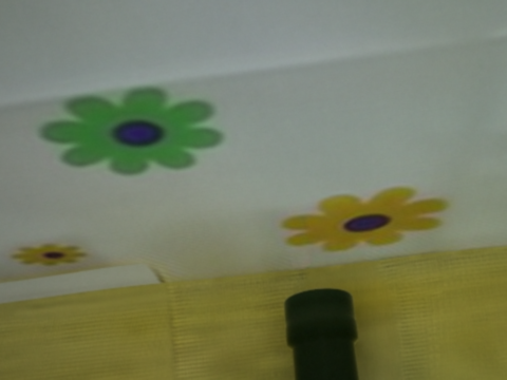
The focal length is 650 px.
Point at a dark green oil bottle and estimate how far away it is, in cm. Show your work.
Position in the image: (308, 331)
Endpoints: (285, 335), (357, 333)
Span in the image = √((357 - 285)² + (335 - 333)²) = 72 px
Physical span ≈ 3.2 cm
Depth = focal length × physical span / span in the image = 650 × 3.2 / 72 = 28.9 cm
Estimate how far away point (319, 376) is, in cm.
27.0
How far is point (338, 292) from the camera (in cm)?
28.6
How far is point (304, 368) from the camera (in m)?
0.275
